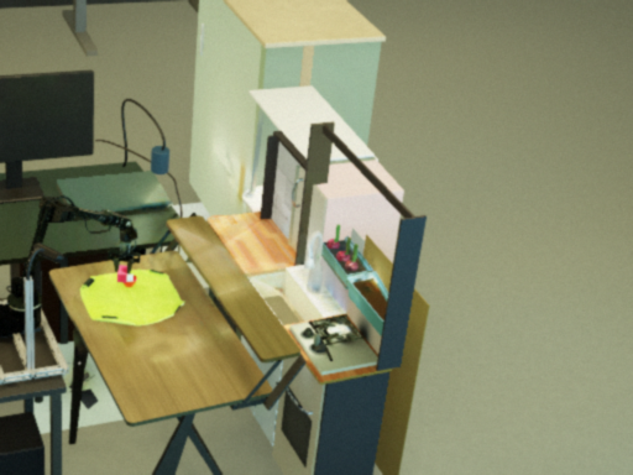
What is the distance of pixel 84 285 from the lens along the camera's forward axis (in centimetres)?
382.8

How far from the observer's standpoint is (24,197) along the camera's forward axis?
4414mm

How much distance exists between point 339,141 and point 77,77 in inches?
38.84

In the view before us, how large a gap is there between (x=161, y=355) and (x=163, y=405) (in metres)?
0.23

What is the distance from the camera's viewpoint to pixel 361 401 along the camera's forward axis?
12.876 ft

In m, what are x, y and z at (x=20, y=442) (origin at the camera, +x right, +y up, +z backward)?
(-0.851, -0.588, -3.549)

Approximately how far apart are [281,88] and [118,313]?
1.47 meters

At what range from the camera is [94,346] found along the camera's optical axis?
3.58 meters

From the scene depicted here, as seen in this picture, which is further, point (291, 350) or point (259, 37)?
point (259, 37)

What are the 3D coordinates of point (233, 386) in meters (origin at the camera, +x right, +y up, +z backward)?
(-0.235, -0.420, -3.482)

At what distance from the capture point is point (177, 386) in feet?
11.34

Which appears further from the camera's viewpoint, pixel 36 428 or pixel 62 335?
pixel 62 335

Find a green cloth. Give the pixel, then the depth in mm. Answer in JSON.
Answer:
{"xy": [155, 299], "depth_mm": 3809}

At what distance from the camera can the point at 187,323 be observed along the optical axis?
12.212ft

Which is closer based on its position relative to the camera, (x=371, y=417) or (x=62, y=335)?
(x=371, y=417)

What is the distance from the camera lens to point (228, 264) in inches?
149.45

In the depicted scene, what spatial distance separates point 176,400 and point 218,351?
25.9 cm

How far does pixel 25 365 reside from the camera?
11.196 feet
